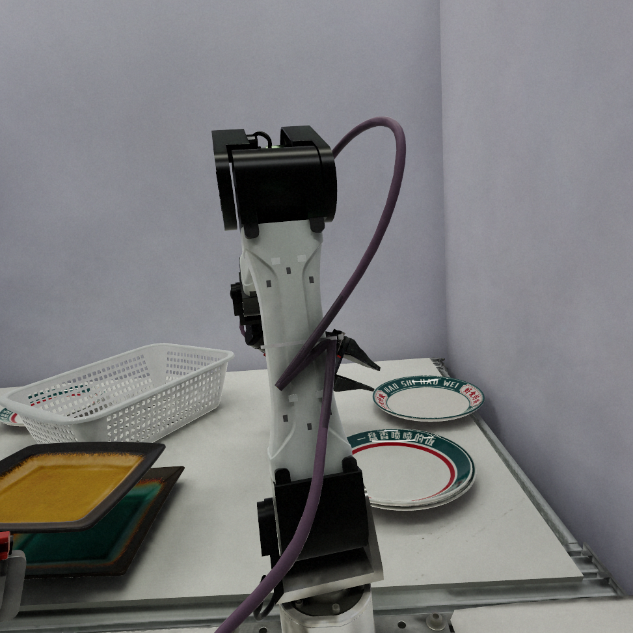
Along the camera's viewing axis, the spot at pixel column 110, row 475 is 568 mm out.
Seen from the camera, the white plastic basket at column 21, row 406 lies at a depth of 735 mm.
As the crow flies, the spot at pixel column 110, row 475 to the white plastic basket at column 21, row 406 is 278 mm.
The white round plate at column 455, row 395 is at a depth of 884 mm.
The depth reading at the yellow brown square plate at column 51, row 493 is 531 mm.
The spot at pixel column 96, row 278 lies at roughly 1119 mm from the camera.
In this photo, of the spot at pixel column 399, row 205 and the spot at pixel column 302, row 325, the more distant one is the spot at pixel column 399, row 205.
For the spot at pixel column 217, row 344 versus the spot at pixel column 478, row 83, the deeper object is the spot at pixel column 217, row 344.
